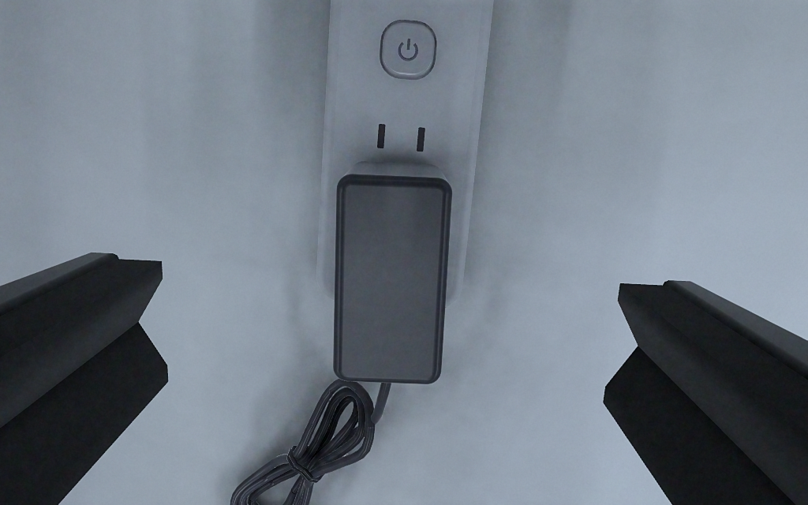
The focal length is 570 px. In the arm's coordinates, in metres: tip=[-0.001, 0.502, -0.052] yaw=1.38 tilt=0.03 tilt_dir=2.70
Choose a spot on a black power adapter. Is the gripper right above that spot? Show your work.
Black power adapter: at (372, 323)
Spot straight below the gripper: (393, 263)
Error right in the image ≈ -0.005 m
Error up in the image ≈ -0.016 m
Image right, in the arm's axes = (cos(yaw), sin(yaw)) = (cos(1.38), sin(1.38)) = (0.190, 0.982)
Image up, in the arm's axes = (-sin(yaw), cos(yaw)) = (-0.982, 0.190)
Move = error right × image right + error up × image up = -0.005 × (0.190, 0.982) + (-0.016) × (-0.982, 0.190) = (0.015, -0.008) m
Goal = tip + move = (-0.001, 0.502) + (0.015, -0.008) = (0.014, 0.494) m
Distance to move = √(0.015² + (-0.008)²) = 0.017 m
Lined up (within 0.02 m)? 0.017 < 0.02, so yes
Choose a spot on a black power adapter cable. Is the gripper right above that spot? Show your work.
Black power adapter cable: at (319, 449)
Spot straight below the gripper: (393, 263)
Error right in the image ≈ -0.027 m
Error up in the image ≈ -0.094 m
Image right, in the arm's axes = (cos(yaw), sin(yaw)) = (cos(1.38), sin(1.38)) = (0.190, 0.982)
Image up, in the arm's axes = (-sin(yaw), cos(yaw)) = (-0.982, 0.190)
Move = error right × image right + error up × image up = -0.027 × (0.190, 0.982) + (-0.094) × (-0.982, 0.190) = (0.087, -0.044) m
Goal = tip + move = (-0.001, 0.502) + (0.087, -0.044) = (0.086, 0.458) m
Distance to move = √(0.087² + (-0.044)²) = 0.097 m
Lined up (within 0.02 m)? 0.097 ≥ 0.02, so no
